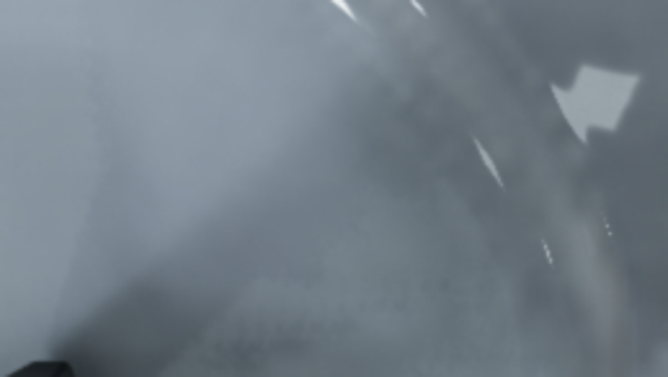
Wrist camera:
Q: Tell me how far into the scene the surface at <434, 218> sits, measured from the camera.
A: roughly 5.4 in
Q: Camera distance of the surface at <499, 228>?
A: roughly 5.4 in
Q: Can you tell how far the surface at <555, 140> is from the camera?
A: roughly 5.3 in
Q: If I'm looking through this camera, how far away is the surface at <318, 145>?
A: roughly 5.4 in
